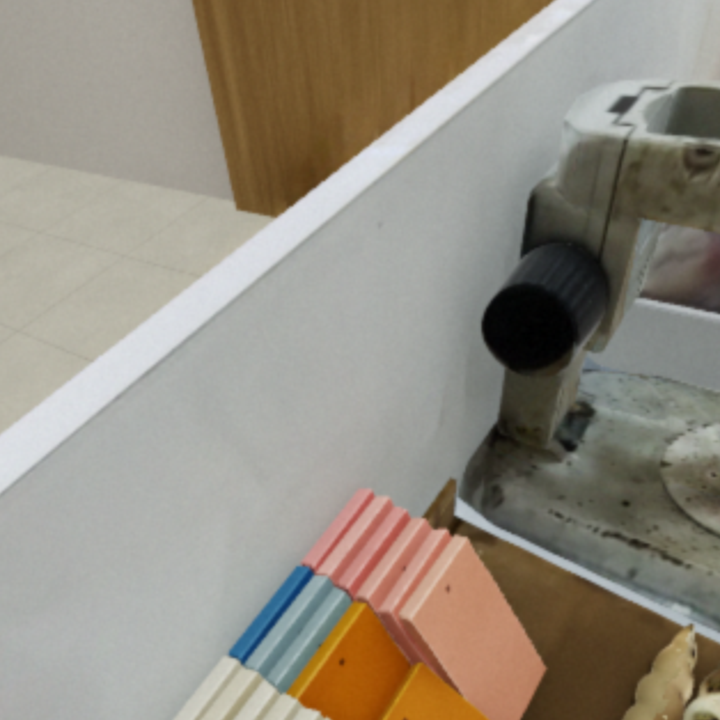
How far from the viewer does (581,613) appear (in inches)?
13.03

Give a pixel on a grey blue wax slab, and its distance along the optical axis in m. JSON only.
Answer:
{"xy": [324, 615], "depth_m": 0.246}

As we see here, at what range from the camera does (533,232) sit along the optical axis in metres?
0.36

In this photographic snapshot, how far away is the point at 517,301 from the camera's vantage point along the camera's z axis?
0.33m

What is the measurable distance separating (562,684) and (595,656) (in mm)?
23

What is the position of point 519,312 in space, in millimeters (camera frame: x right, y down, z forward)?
(75, -18, 333)

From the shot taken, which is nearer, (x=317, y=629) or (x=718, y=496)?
(x=317, y=629)

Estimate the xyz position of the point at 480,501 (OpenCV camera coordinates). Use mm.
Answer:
(78, 96, 424)

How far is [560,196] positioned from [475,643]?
0.715 feet

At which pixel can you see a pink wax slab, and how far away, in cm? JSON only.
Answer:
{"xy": [377, 542], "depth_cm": 27.3}

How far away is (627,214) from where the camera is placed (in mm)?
326

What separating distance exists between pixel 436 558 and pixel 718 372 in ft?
1.01

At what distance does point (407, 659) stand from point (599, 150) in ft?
0.78

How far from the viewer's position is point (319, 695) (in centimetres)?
22.7

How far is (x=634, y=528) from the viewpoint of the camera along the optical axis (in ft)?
1.26

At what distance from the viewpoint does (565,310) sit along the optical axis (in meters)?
0.32

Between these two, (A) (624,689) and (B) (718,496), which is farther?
(B) (718,496)

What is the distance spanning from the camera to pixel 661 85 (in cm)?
35.2
